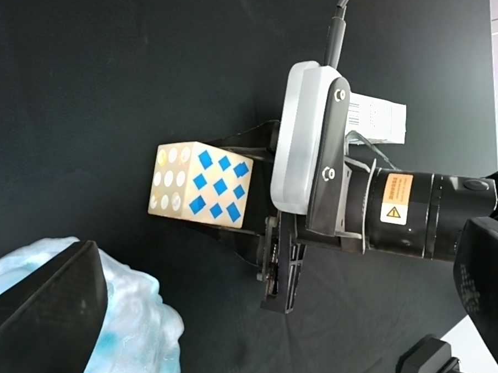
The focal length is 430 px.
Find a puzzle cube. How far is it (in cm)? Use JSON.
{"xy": [198, 169], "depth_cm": 31.4}
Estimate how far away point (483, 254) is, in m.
0.107
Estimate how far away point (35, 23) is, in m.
0.292
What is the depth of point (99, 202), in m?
0.326
